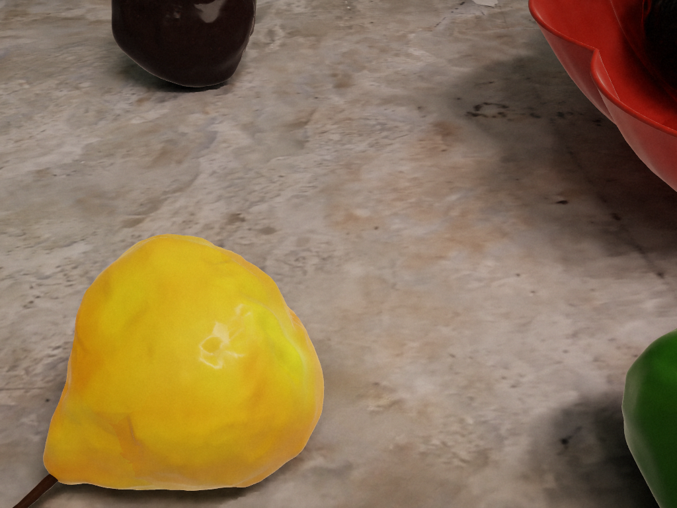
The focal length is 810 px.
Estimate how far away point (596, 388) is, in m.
0.22
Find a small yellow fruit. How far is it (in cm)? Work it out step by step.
Position in the image: (216, 342)
Endpoints: (68, 360), (308, 439)
Span in pixels = √((308 − 68)² + (439 − 360)²) = 253 px
Real span ≈ 5.3 cm
Distance from the camera = focal length × real span ÷ span in pixels = 810 × 5.3 ÷ 253 = 17.0 cm
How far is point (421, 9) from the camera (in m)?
0.44
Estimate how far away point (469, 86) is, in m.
0.36
